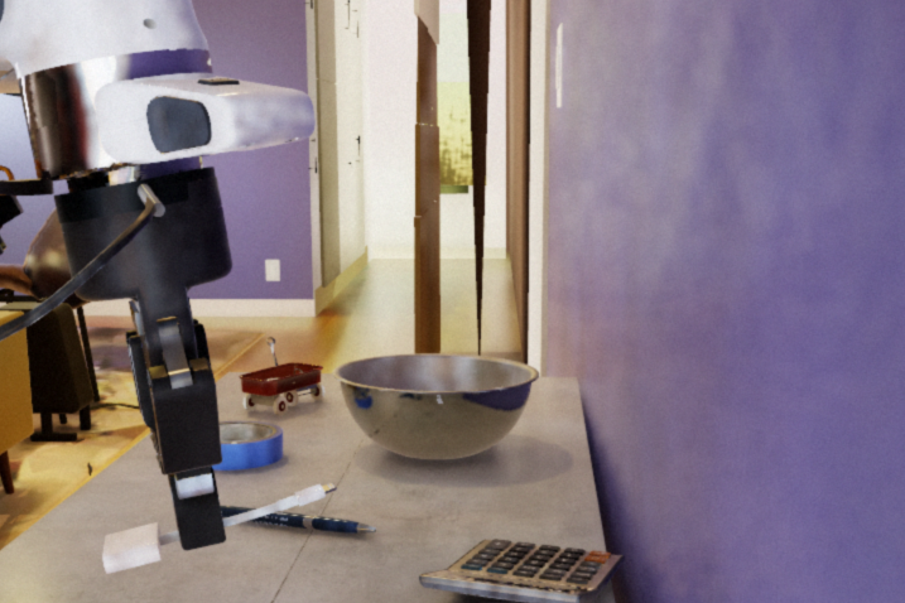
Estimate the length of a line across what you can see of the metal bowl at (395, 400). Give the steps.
Physical size: about 16.6 cm
Opposite edges: (347, 406), (526, 406)
Size in the image = 526 - 347 = 179 px
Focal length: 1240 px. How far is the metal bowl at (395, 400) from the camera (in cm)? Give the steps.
Distance = focal length * physical size / size in the image = 1240 * 16.6 / 179 = 115.0 cm
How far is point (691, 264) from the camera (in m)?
0.651
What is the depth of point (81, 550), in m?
0.915
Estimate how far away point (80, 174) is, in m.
0.549
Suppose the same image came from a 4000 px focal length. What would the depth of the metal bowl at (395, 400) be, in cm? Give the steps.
Distance = focal length * physical size / size in the image = 4000 * 16.6 / 179 = 370.9 cm
